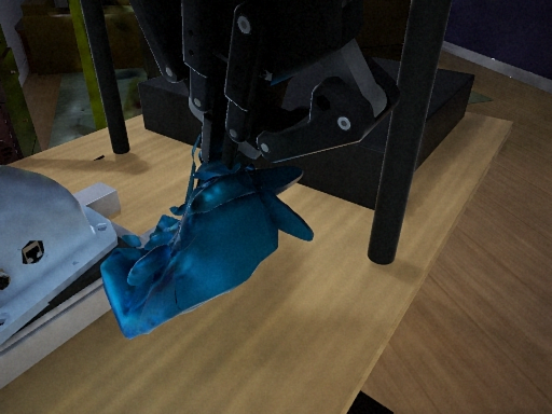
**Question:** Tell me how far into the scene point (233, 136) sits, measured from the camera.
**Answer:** 7.5in

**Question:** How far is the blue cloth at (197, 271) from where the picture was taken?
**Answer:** 8.6in

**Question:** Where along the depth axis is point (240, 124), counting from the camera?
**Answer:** 7.1in

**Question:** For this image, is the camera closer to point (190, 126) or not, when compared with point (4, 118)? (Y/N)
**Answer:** Y

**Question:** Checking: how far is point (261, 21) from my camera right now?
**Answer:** 5.4in

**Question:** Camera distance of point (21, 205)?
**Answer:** 13.9in

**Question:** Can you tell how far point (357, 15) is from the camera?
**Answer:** 5.3in

